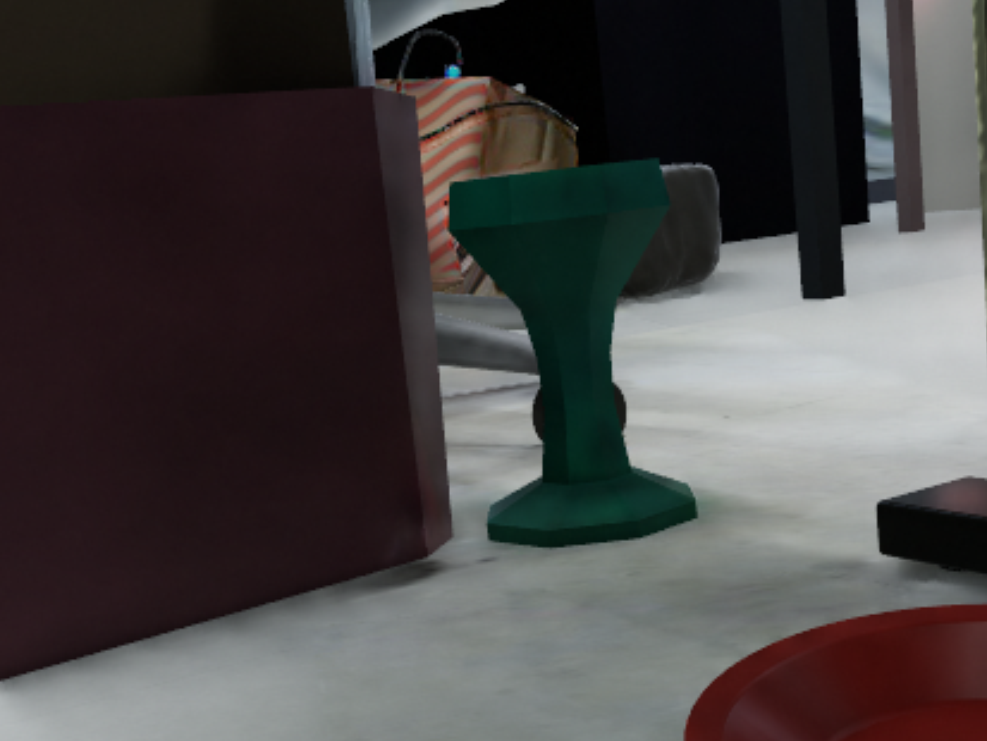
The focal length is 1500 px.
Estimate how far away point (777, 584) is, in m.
0.746
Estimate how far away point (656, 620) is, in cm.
70.9
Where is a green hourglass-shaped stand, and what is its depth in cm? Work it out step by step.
Location: (601, 223)
Edge pixels: (553, 170), (595, 542)
Size in the image = sqrt((595 - 553)**2 + (542 - 170)**2) = 374 px
Real size ~ 21.1 cm
Distance from the camera = focal length * real size / size in the image = 1500 * 21.1 / 374 = 84.6 cm
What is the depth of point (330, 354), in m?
0.823
